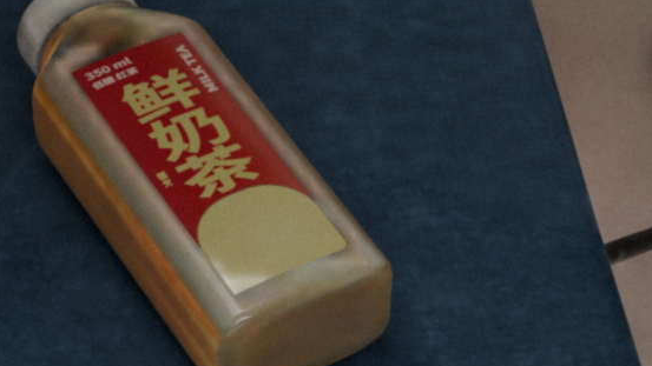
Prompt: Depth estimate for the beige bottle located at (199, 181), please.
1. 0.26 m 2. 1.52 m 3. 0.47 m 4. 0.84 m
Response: 4.

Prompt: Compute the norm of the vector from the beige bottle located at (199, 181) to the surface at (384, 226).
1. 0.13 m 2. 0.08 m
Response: 2.

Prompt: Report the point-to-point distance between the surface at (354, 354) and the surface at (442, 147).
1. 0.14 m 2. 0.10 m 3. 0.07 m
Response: 2.

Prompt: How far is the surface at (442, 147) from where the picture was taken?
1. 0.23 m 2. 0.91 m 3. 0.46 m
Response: 2.

